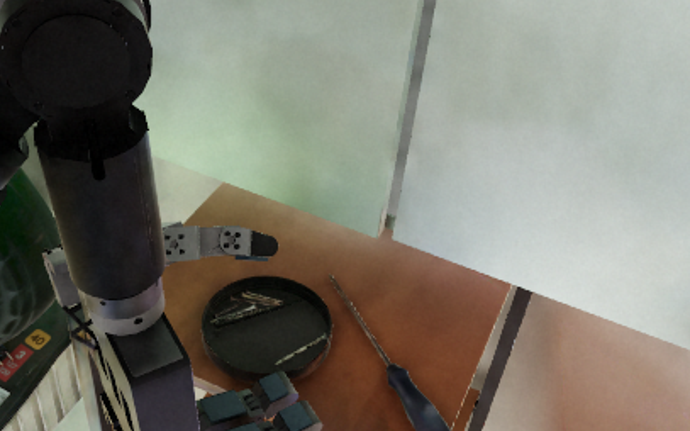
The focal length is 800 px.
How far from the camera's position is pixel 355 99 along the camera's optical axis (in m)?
0.61

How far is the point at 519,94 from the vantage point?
0.56 m

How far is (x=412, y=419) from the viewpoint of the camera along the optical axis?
0.67 m

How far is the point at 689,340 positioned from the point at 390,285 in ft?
0.96

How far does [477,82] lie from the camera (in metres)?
0.56

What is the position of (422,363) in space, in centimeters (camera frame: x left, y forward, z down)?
(-7.2, 73.6, 13.7)

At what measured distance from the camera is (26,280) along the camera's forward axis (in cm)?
100.1

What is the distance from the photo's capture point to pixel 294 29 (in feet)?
1.96

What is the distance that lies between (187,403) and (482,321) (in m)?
0.41

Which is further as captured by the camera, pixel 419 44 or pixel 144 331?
pixel 419 44

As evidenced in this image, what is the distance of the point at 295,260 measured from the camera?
0.82 m

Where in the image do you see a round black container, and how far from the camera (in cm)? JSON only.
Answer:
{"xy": [277, 338], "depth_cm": 73.9}

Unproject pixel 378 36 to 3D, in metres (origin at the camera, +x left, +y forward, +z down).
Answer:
(-0.024, 0.573, -0.127)

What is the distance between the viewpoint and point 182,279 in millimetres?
787

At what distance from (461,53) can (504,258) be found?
17.6 centimetres

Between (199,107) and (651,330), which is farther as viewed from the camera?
(199,107)

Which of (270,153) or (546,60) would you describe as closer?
(546,60)

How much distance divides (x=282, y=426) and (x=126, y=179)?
0.31 meters
